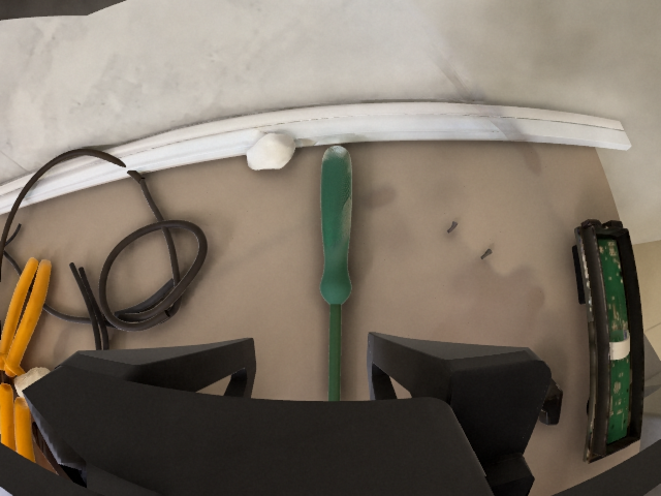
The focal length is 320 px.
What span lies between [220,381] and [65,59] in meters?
0.249

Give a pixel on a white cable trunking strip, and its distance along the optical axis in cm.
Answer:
(520, 127), 23.7 cm

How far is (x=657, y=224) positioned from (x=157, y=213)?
1.426m

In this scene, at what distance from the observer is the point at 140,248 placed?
0.722 ft

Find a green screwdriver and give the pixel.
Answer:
[342,191]

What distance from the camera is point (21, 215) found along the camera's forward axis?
233 mm

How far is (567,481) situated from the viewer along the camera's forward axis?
16.0 centimetres

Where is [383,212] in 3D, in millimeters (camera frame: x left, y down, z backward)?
(-38, -25, -226)

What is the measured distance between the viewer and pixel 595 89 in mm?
212

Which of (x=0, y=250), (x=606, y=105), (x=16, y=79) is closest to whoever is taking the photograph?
(x=16, y=79)

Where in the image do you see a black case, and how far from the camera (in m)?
(593, 260), 0.184 m

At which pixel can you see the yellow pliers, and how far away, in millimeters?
[12,358], 173 millimeters

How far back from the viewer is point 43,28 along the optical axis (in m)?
0.108

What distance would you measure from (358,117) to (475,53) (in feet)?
0.351

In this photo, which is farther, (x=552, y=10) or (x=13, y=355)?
(x=13, y=355)

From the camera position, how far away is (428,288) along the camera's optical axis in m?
0.210

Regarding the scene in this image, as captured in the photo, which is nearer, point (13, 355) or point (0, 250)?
point (13, 355)

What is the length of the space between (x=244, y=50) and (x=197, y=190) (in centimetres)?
11.2

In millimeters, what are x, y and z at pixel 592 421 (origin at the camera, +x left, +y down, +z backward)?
(-192, 127, -155)

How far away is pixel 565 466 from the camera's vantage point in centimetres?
16.4

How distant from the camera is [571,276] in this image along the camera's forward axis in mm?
210
